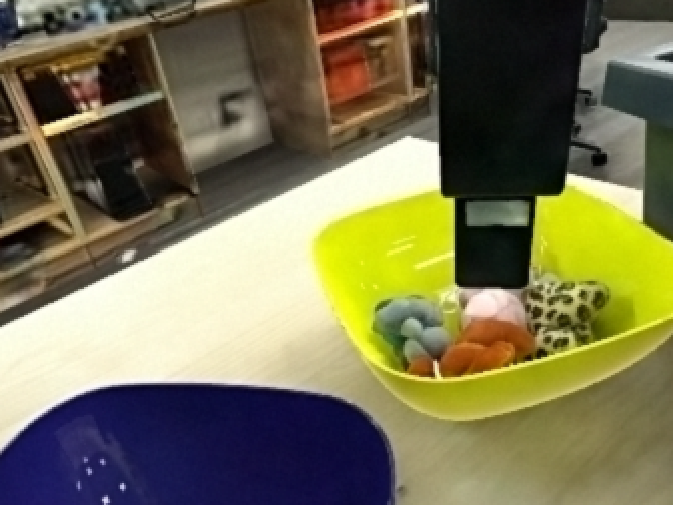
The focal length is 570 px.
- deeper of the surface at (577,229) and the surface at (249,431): the surface at (577,229)
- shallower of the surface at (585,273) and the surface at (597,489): the surface at (597,489)
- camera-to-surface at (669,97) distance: 32.2 cm
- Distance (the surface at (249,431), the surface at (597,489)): 18.4 cm
